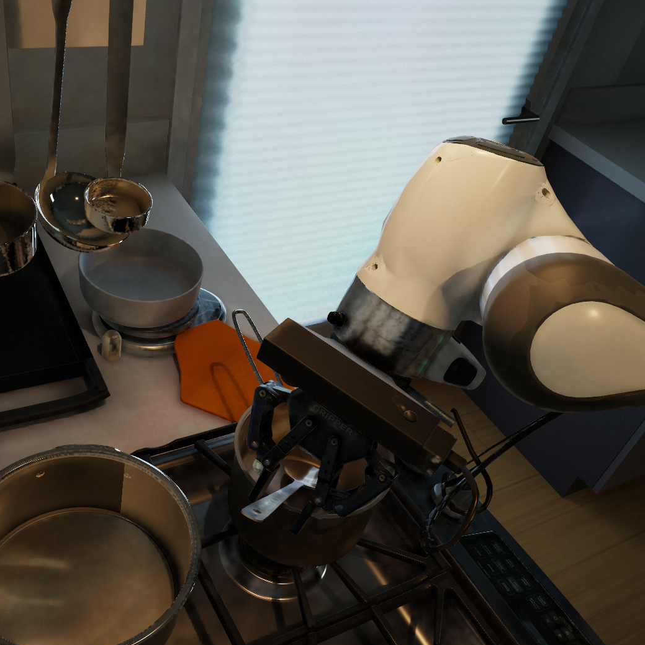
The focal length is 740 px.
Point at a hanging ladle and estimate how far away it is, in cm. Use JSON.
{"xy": [51, 205], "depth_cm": 59.6}
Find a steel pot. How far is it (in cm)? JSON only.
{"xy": [66, 602], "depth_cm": 71.9}
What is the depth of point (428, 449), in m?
0.490
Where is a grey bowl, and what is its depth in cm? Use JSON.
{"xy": [145, 281], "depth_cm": 110.4}
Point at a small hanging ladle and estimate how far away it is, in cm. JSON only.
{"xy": [114, 215], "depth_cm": 58.9}
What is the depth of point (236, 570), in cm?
85.8
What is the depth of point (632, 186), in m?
1.788
